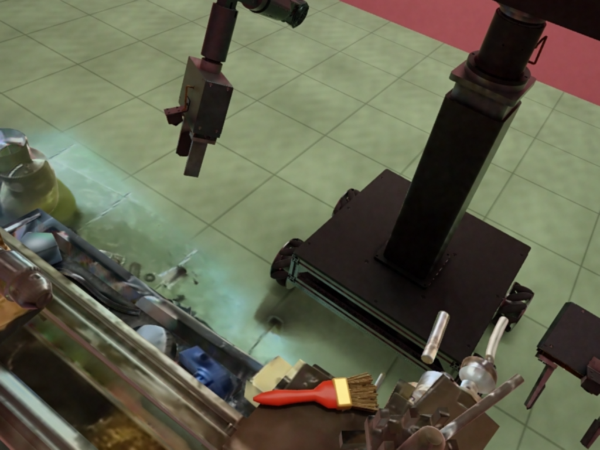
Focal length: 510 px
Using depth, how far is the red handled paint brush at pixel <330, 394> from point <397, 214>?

Somewhere around 3.6 feet.

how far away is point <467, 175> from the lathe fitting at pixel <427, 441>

I'd say 3.0 feet.

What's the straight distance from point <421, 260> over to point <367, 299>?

0.6 feet

